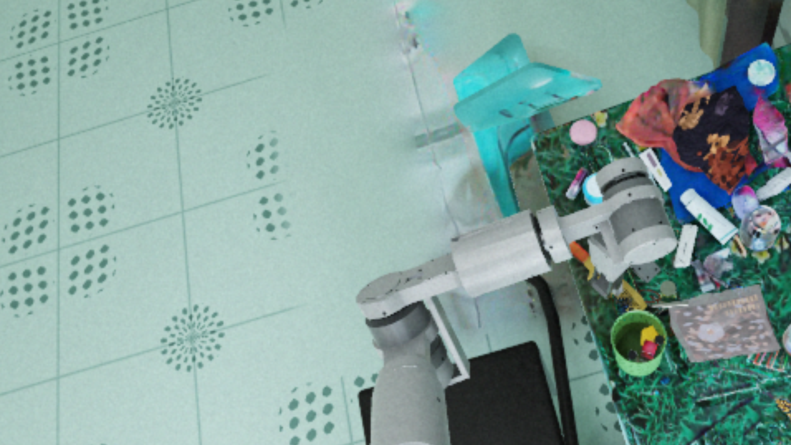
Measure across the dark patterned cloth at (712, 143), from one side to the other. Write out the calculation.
Real span ≈ 12.5 cm
Edge pixels: (680, 157), (747, 130)
Span in pixels = √((747 - 680)² + (157 - 130)²) = 72 px
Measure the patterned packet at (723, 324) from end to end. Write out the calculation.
Real span ≈ 14.9 cm
Edge pixels: (675, 333), (769, 317)
Span in pixels = √((769 - 675)² + (333 - 317)²) = 95 px
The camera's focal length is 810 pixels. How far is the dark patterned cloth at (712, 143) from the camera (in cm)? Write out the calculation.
Distance = focal length · real span / span in pixels = 810 · 12.5 / 72 = 140.6 cm
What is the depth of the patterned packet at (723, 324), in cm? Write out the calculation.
Distance = focal length · real span / span in pixels = 810 · 14.9 / 95 = 127.0 cm
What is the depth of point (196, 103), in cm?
259.2
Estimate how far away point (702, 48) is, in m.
2.325
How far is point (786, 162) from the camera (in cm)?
139.3
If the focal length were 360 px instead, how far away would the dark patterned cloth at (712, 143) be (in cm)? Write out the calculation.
Distance = focal length · real span / span in pixels = 360 · 12.5 / 72 = 62.5 cm
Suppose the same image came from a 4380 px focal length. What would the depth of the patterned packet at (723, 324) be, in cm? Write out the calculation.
Distance = focal length · real span / span in pixels = 4380 · 14.9 / 95 = 687.0 cm
